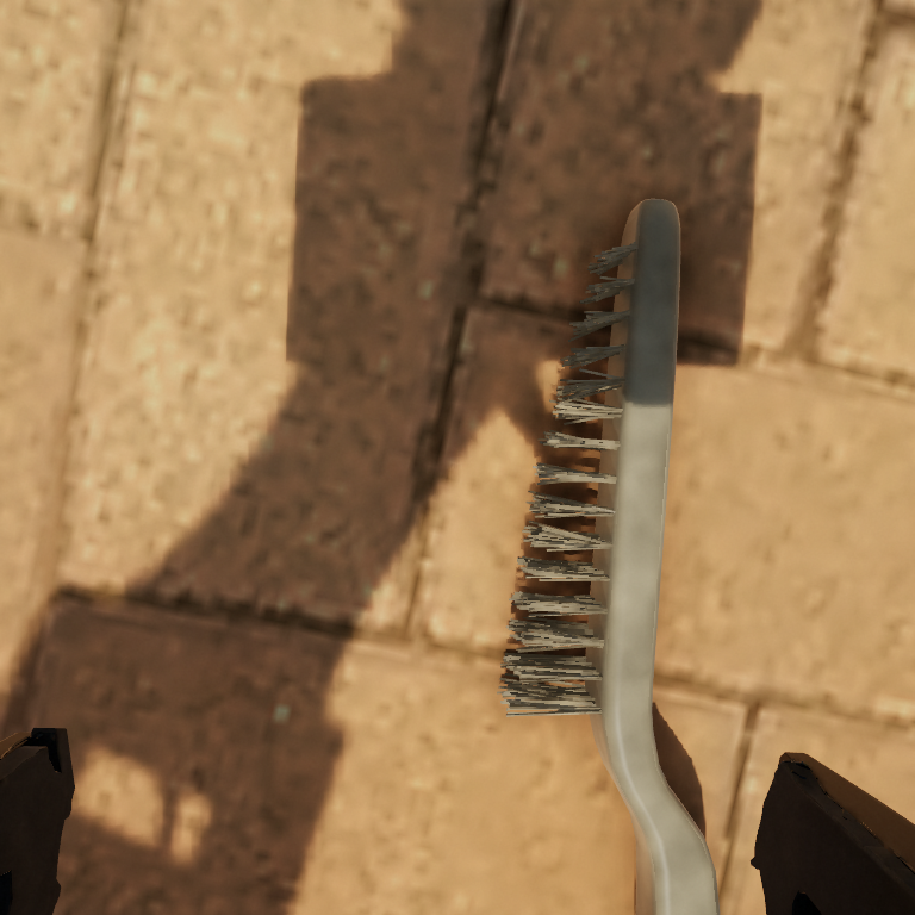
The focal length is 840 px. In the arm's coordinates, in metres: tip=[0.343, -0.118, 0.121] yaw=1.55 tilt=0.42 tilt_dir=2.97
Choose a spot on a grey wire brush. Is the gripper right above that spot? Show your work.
Grey wire brush: pixel (663, 888)
Where the gripper would land: (402, 579)
Error right in the image ~ 0.073 m
Error up in the image ~ -0.078 m
Image right, in the arm's axes = (cos(yaw), sin(yaw)) = (cos(1.55), sin(1.55)) = (0.021, 1.000)
Image up, in the arm's axes = (-sin(yaw), cos(yaw)) = (-1.000, 0.021)
Move = error right * image right + error up * image up = 0.073 * (0.021, 1.000) + (-0.078) * (-1.000, 0.021) = (0.080, 0.071) m
New position = tip + move = (0.343, -0.118) + (0.080, 0.071) = (0.423, -0.047) m
Distance to move = sqrt(0.080**2 + 0.071**2) = 0.107 m
Lined up (within 0.02 m)? 0.107 >= 0.02, so no
